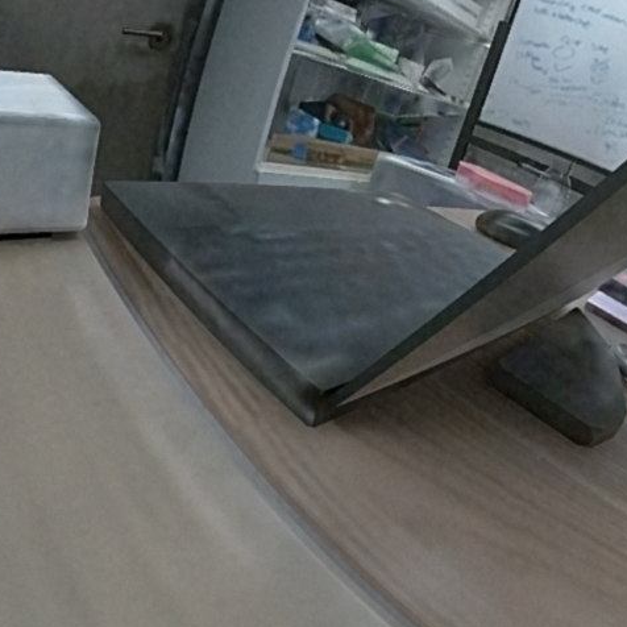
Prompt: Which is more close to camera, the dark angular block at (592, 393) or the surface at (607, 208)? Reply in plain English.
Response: The closer one is the surface at (607, 208).

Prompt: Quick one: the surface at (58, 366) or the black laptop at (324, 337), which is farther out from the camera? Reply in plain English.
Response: The black laptop at (324, 337), it's more distant.

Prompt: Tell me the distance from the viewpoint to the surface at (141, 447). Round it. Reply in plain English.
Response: That's 4 inches.

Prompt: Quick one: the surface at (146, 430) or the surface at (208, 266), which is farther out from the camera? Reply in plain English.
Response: The surface at (208, 266) is farther.

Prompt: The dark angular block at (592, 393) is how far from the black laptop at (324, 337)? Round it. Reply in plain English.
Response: Best guess: 6 inches.

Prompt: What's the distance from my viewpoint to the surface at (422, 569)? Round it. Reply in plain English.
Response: The surface at (422, 569) sits about 5 inches away.

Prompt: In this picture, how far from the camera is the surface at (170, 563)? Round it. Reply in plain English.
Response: It's about 3 inches away.

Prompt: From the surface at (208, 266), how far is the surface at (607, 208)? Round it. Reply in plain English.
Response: Just about 7 inches.

